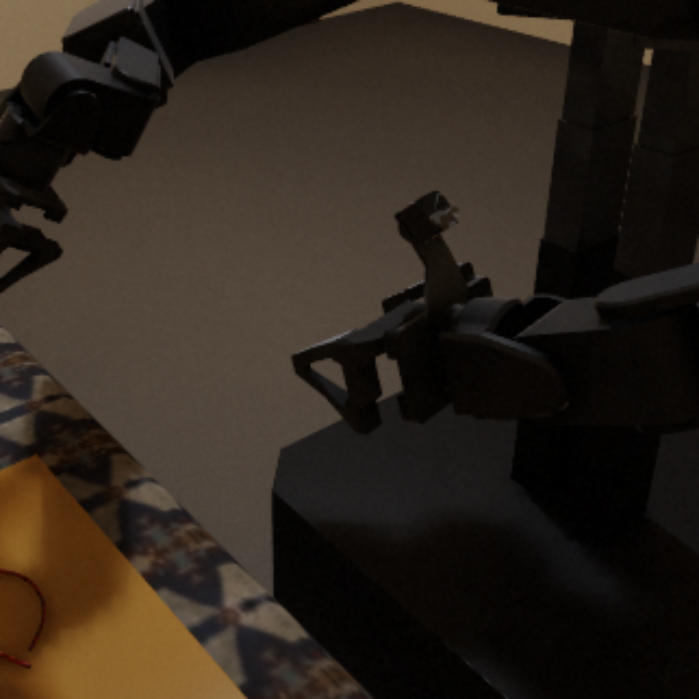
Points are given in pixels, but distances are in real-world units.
distance the spot at x=222, y=226 to the spot at x=285, y=307	0.43 meters
nearer item, the spot at x=621, y=428 vs the spot at x=268, y=311	The spot at x=621, y=428
the spot at x=285, y=307 distance to camera	2.21 meters
point-to-point distance the spot at x=94, y=96–the spot at x=461, y=428	0.81 meters
less depth (the spot at x=222, y=226 vs the spot at x=94, y=96)	The spot at x=94, y=96
direct distance the spot at x=44, y=472–the spot at x=268, y=311	1.17 meters
lens-to-spot at x=44, y=472 distance	1.05 meters
range to the spot at x=461, y=428	1.45 meters
